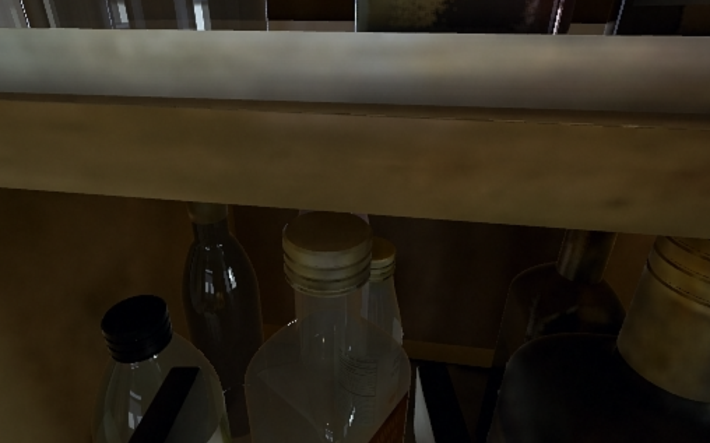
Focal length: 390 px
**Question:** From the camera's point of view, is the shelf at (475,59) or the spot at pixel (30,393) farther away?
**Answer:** The spot at pixel (30,393) is deeper.

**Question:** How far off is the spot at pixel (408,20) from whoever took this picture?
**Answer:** Its depth is about 7.6 cm.

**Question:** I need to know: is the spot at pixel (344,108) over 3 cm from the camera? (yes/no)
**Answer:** Yes.

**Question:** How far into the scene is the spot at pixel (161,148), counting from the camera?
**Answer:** Roughly 7.4 cm from the viewpoint.

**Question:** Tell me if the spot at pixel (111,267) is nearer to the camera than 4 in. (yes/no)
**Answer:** No.

